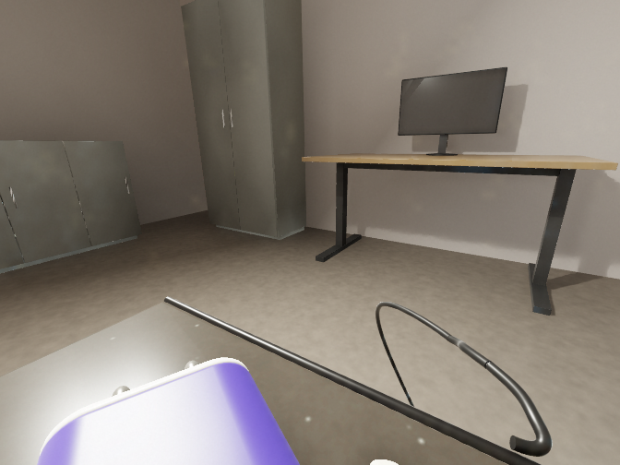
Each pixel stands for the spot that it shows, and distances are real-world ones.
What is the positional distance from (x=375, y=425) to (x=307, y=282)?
171.3 cm

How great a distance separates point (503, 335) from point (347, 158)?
119.3 centimetres

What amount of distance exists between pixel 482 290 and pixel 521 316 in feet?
0.908

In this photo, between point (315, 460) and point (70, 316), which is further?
point (70, 316)

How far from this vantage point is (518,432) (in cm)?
81.6

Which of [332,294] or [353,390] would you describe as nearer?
[353,390]

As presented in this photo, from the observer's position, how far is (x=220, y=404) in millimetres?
60

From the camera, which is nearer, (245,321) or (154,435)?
(154,435)

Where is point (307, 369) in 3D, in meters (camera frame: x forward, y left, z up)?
(0.109, 0.001, -0.053)

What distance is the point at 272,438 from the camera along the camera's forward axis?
0.178ft

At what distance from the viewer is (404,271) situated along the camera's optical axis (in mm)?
1899

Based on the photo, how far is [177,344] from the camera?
12.4cm

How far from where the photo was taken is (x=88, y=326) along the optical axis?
55.08 inches

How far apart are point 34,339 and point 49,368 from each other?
1697 mm

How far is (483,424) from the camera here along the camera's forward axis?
0.843m

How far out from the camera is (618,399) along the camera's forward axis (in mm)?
911

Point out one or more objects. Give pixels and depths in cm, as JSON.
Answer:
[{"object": "cable", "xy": [518, 444], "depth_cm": 7.5}]

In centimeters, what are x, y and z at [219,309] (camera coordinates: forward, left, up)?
(151.0, 46.6, -40.5)
